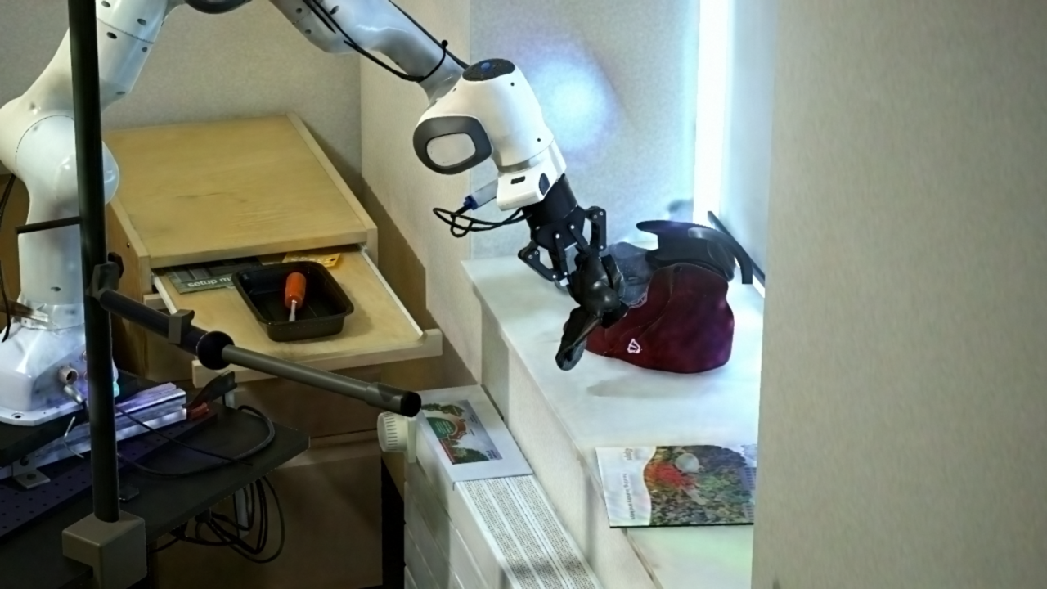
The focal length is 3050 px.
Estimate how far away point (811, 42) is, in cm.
312.4
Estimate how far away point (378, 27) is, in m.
4.097
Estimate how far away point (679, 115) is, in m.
4.707
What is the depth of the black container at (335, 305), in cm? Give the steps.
Real size: about 15.5 cm
Edge pixels: (247, 307), (345, 293)
Size in pixels = sqrt((345 - 247)^2 + (307 - 293)^2) = 99 px
Distance from the camera = focal length * real size / size in pixels = 3050 * 15.5 / 99 = 477.5 cm
